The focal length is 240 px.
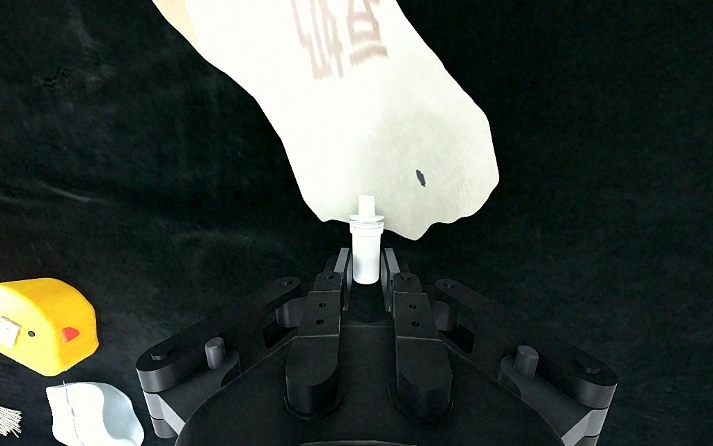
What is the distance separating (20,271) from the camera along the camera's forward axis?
0.729ft

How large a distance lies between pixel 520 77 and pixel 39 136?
1.173ft

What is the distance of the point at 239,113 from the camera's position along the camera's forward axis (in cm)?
17.7

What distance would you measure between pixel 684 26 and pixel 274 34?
245 mm

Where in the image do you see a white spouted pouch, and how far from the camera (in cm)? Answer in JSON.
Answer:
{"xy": [412, 137], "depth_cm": 12.8}

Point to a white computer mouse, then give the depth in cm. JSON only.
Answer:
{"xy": [104, 412], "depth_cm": 23.1}

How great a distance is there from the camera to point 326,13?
11.0 cm

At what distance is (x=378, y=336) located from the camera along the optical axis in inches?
3.06

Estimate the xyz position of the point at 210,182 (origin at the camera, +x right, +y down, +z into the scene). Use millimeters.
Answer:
(-115, -31, 191)

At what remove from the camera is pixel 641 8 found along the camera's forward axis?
5.83 inches

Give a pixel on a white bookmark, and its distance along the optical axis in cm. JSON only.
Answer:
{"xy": [10, 419], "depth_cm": 26.9}

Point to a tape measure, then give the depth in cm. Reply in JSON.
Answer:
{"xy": [65, 328], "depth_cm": 20.5}

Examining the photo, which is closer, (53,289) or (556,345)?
(556,345)

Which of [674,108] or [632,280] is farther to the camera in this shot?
[632,280]

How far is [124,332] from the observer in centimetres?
23.4

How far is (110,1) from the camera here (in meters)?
0.163

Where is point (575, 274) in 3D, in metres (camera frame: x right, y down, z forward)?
(0.175, 0.041, 0.194)

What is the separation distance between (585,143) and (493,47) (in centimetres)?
9.3

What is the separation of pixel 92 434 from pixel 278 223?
27.3 cm

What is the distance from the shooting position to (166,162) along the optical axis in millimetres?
189

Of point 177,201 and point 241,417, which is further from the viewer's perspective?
point 177,201
